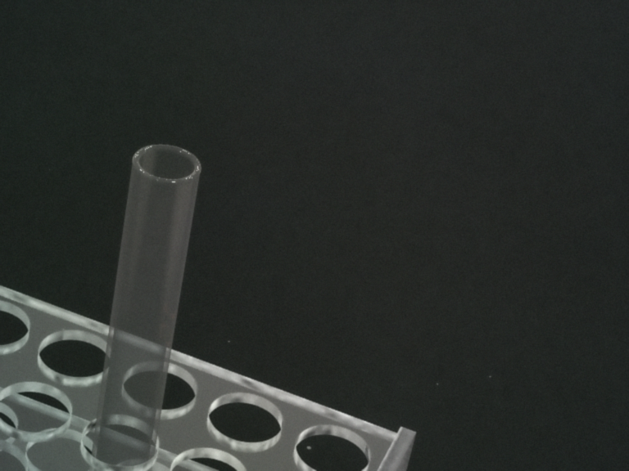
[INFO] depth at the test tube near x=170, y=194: 48.0 cm
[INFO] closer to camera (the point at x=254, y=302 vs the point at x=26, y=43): the point at x=254, y=302
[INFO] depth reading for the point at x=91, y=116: 77.6 cm
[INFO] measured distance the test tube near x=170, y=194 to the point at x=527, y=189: 32.6 cm
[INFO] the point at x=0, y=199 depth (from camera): 72.4 cm
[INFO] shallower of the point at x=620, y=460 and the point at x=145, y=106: the point at x=620, y=460
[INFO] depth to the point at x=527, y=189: 78.6 cm
